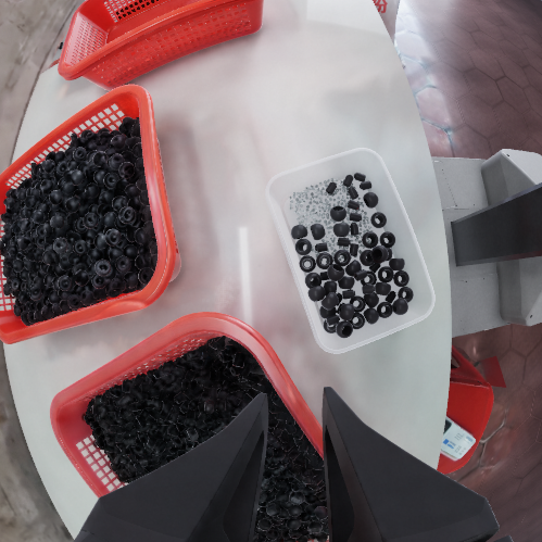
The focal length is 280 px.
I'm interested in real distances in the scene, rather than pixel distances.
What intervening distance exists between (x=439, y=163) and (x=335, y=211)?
1.952 ft

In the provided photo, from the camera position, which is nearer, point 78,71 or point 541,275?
point 78,71

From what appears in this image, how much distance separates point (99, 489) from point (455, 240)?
2.853ft

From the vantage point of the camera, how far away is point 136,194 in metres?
0.262

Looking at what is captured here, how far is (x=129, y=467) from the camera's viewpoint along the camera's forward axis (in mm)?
242

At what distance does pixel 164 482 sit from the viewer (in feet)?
0.133

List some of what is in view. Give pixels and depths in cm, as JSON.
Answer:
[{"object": "translucent plastic tray", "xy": [331, 166], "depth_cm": 26.7}]

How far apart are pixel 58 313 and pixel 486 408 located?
32.80 inches

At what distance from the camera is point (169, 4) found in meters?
0.329

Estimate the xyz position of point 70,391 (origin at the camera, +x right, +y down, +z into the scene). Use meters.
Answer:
(-0.210, 0.129, 0.221)

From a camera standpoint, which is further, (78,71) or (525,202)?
(525,202)

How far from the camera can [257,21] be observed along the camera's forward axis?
0.957ft

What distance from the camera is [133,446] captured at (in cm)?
24.4

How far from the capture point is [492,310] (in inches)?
23.92

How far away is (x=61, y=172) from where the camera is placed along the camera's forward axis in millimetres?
255

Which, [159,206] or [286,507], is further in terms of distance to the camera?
[286,507]

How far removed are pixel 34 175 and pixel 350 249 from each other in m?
0.424

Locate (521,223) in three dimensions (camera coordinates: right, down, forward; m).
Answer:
(0.456, -0.080, 0.356)
